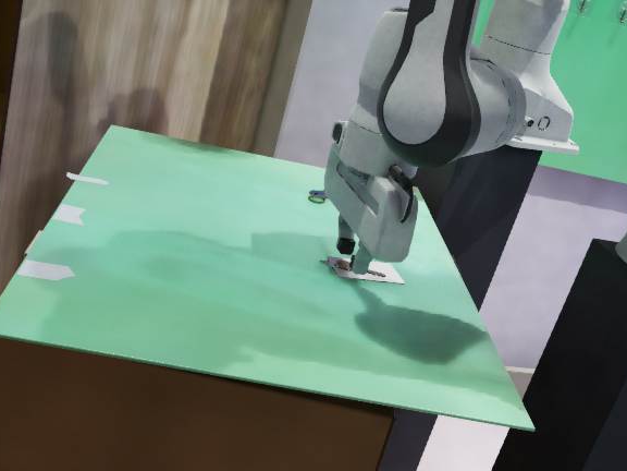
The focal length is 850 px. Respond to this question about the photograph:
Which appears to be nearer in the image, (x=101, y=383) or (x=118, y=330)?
(x=118, y=330)

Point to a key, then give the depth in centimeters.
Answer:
[384,274], 101.9 centimeters

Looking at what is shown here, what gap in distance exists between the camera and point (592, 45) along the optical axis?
1.710 metres

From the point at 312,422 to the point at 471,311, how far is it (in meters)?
0.250

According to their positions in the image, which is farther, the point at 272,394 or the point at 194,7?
the point at 194,7

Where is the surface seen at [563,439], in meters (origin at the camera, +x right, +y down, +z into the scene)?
(0.293, 0.240, 1.010)

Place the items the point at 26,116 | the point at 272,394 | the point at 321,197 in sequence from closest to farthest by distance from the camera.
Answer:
the point at 272,394 → the point at 321,197 → the point at 26,116

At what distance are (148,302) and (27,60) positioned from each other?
0.721m

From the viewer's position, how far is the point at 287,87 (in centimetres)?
161.8

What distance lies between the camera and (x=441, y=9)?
30.17 inches

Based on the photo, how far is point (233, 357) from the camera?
0.770 m

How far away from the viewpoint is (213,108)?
1694 mm

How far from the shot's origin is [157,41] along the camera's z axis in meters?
1.531

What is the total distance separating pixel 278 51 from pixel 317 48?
15.5cm

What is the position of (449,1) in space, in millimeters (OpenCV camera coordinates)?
(121, -208, 763)

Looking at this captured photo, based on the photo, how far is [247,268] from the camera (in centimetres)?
95.0

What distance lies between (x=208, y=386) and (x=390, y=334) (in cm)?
19.5

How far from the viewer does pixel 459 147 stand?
0.783 metres
